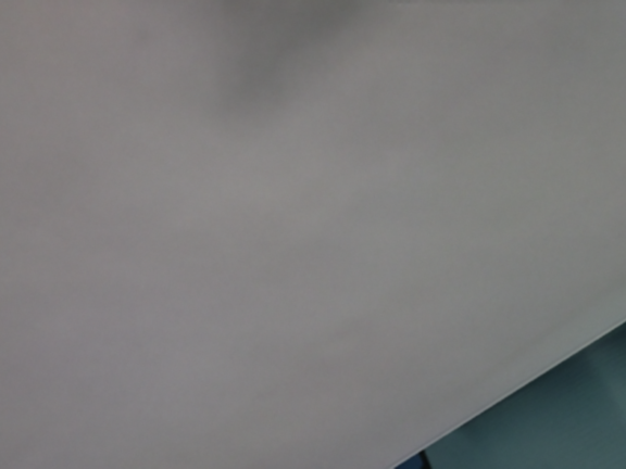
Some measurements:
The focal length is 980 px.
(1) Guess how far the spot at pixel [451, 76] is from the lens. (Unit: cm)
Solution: 29.8
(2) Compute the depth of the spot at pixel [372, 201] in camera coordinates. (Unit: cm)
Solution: 33.5
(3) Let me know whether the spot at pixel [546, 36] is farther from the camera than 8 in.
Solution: yes
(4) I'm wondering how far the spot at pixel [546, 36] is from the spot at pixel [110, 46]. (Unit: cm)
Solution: 13.3
